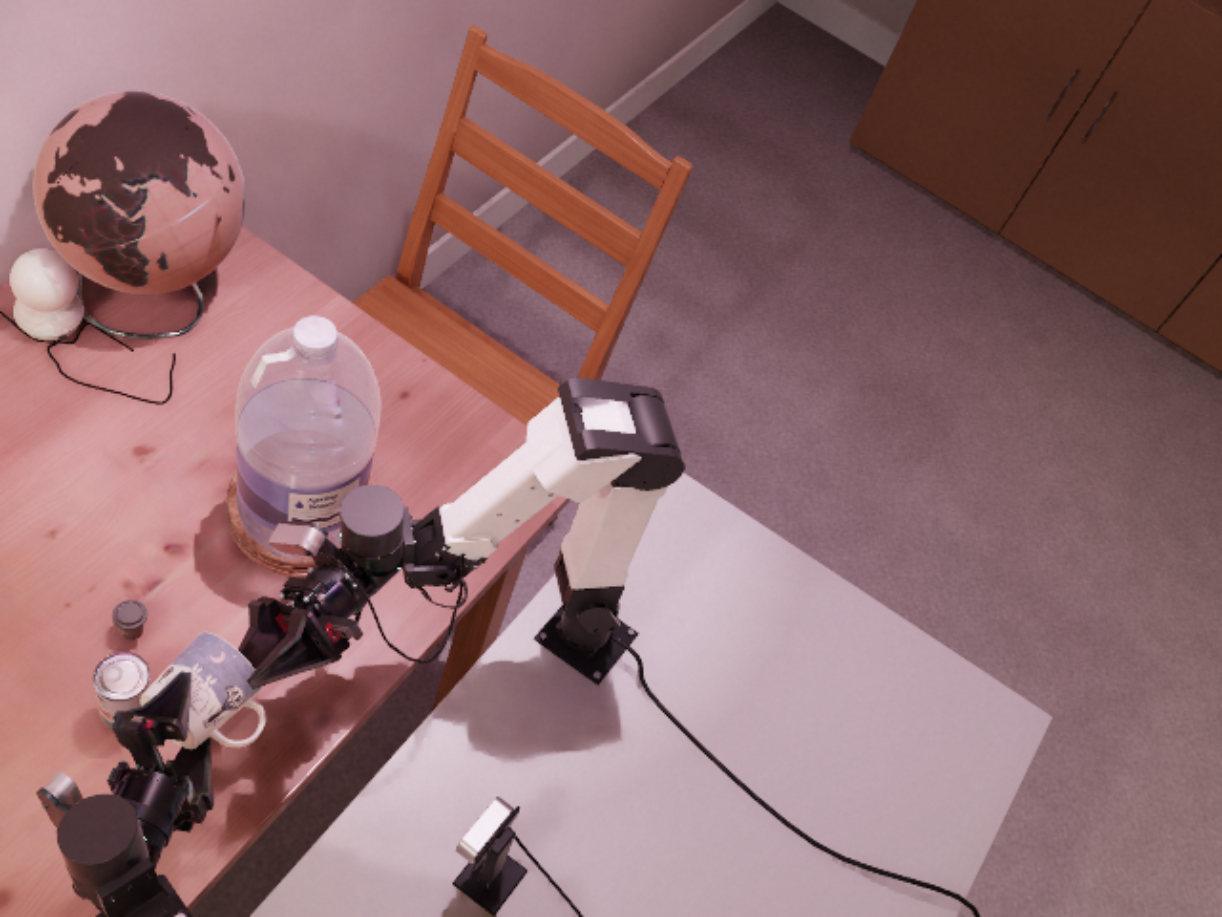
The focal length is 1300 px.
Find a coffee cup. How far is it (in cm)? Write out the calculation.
Position in the image: (222, 684)
Opposite edges: (172, 664), (254, 740)
Size in pixels = √((254 − 172)² + (740 − 664)²) = 112 px
True size ≈ 10.5 cm
Distance from the camera = focal length × true size ÷ size in pixels = 1300 × 10.5 ÷ 112 = 121.9 cm
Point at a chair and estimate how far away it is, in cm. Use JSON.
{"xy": [495, 369], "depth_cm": 219.0}
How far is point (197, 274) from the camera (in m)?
1.599
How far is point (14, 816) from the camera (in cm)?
130.5
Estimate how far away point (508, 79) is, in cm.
196.2
